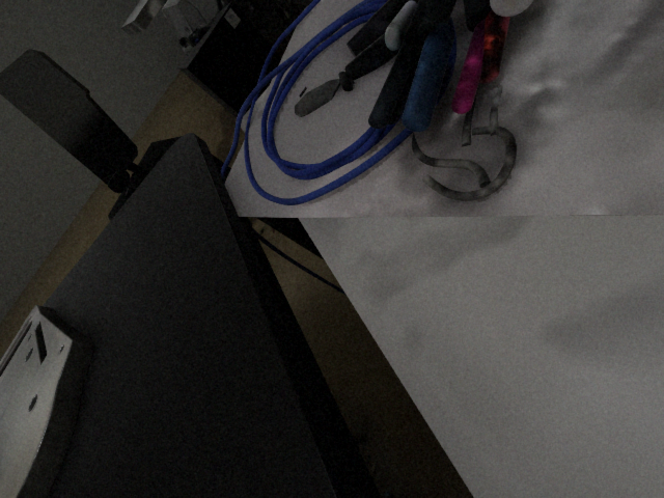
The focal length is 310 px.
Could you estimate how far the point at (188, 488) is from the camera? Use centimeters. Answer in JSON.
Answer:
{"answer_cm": 15.6}
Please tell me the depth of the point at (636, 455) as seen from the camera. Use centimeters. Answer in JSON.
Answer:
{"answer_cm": 9.0}
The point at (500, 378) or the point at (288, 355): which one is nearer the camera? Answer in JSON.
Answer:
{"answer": "point at (500, 378)"}
